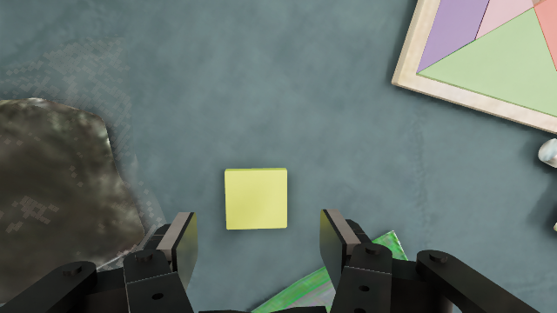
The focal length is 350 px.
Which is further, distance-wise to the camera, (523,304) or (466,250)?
(466,250)

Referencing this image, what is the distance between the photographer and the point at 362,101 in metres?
0.199

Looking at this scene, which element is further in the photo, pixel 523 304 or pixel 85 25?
pixel 85 25

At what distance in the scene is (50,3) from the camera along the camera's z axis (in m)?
0.177

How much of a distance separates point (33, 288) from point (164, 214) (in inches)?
4.47

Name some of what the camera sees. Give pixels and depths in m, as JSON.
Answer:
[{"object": "wooden tangram board", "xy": [411, 82], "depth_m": 0.190}]

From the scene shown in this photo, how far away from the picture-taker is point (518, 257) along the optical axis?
22.8 cm

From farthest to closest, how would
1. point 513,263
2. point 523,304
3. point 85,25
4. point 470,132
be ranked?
point 513,263 > point 470,132 > point 85,25 > point 523,304

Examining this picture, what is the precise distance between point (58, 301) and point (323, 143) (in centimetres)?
14.8

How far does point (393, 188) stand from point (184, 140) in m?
0.127

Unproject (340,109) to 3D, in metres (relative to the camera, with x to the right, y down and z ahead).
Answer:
(0.036, -0.027, 0.199)

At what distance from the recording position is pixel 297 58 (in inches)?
7.53

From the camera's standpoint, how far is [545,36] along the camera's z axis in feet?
0.622

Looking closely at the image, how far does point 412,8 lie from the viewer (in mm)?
190

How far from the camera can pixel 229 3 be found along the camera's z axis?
7.21 inches

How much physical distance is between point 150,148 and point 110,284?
0.347 feet

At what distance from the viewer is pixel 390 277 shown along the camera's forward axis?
0.086 metres

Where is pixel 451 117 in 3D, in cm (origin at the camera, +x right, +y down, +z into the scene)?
(10.1, -2.3, 20.5)
